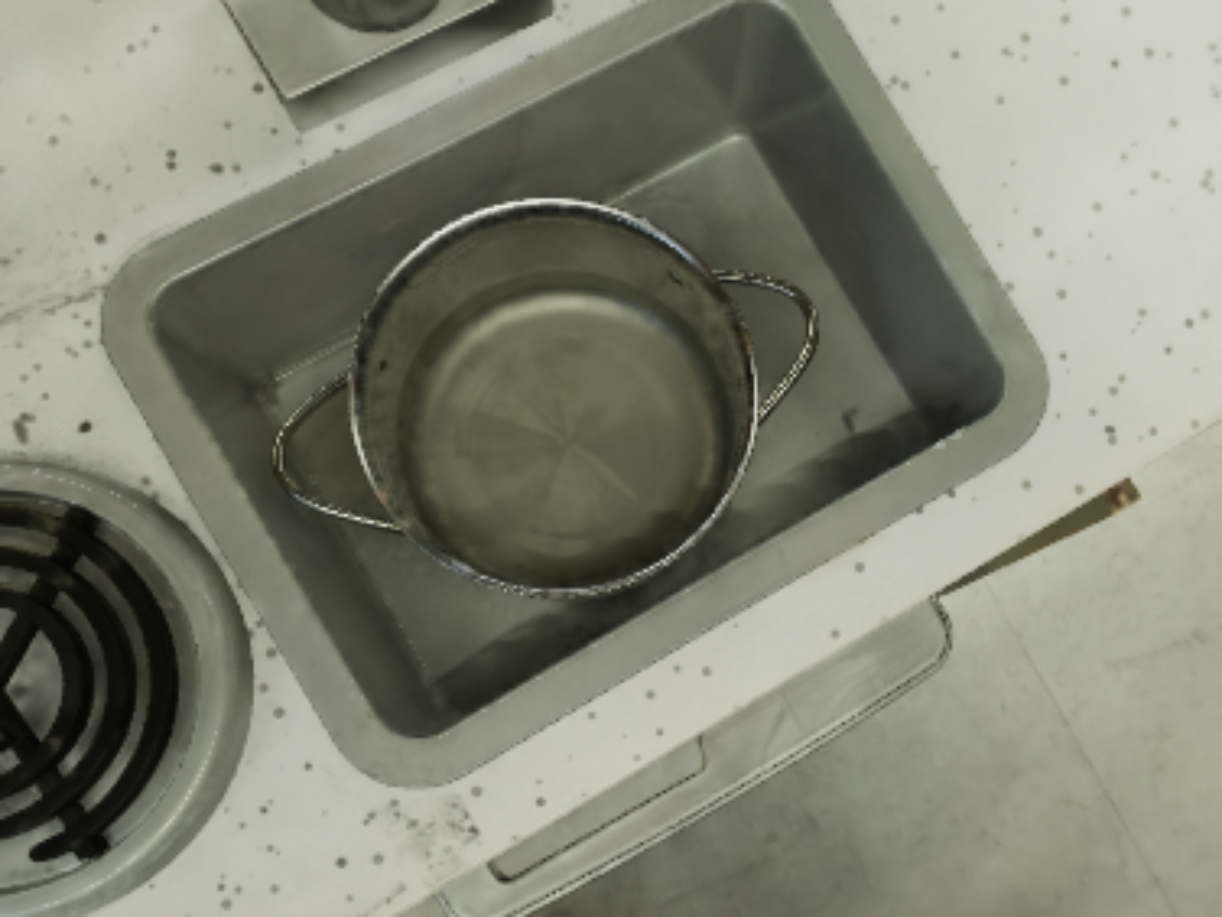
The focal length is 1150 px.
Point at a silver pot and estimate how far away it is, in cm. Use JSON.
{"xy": [502, 437], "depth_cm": 42.2}
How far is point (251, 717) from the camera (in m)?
0.34
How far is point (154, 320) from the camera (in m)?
0.35
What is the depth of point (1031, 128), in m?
0.39
